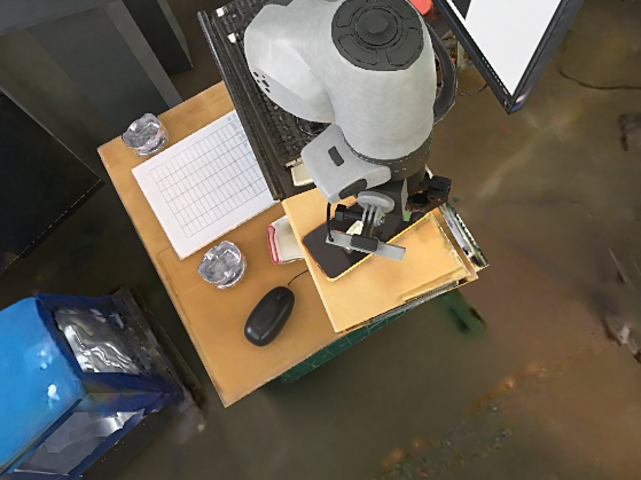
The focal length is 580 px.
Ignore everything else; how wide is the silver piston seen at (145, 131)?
3.0 inches

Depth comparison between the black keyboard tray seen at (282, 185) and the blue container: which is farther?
the blue container

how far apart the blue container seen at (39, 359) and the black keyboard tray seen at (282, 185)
25.8 inches

